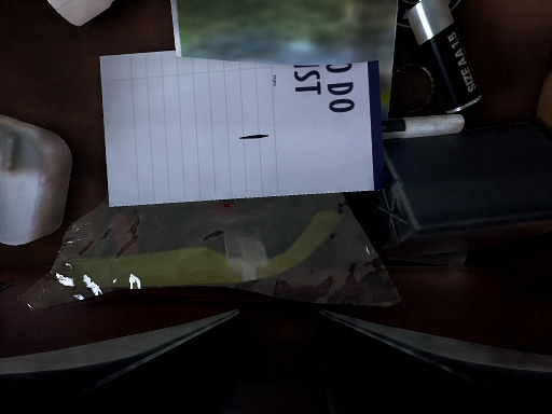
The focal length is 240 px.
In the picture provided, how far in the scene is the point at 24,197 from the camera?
0.375 ft

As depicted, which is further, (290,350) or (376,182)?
(376,182)

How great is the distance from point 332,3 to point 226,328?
13.0 centimetres

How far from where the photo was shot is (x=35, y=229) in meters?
0.119

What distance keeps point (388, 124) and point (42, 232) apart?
178 millimetres

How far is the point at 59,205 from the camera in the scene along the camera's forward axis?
0.128 meters

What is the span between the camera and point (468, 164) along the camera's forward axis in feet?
0.349

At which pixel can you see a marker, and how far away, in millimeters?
(449, 125), 113 millimeters

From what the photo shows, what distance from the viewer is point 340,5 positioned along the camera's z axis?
4.13 inches

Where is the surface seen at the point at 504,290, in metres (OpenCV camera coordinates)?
(0.111, 0.041, 0.119)

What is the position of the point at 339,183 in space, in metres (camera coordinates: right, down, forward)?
(0.029, -0.011, 0.111)

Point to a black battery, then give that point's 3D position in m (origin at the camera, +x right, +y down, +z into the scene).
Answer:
(440,23), at (0.068, -0.076, 0.101)

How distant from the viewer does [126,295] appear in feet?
0.377

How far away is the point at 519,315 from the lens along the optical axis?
0.335 feet

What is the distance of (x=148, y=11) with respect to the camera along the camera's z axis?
0.367 ft

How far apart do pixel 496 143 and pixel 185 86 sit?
0.144 meters

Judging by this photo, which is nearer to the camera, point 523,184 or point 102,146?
point 523,184

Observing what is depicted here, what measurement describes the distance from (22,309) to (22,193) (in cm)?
5.2
